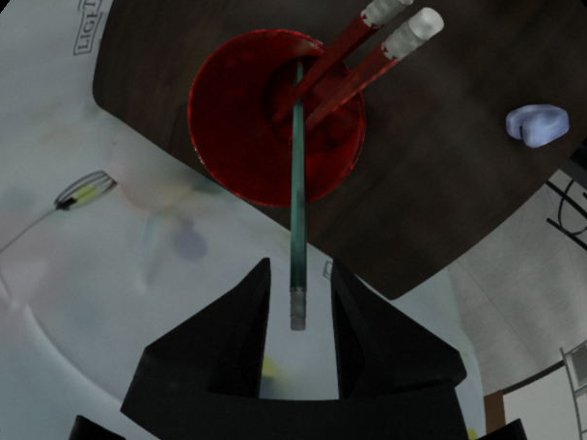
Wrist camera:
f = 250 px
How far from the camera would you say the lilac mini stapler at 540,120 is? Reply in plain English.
The camera is 0.123 meters from the lilac mini stapler at 540,120.
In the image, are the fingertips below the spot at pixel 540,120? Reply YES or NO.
YES.
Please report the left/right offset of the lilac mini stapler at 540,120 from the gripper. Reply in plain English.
Something like 0.198 meters right.
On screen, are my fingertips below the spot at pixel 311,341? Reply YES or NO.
NO.
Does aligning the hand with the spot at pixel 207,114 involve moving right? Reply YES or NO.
NO.
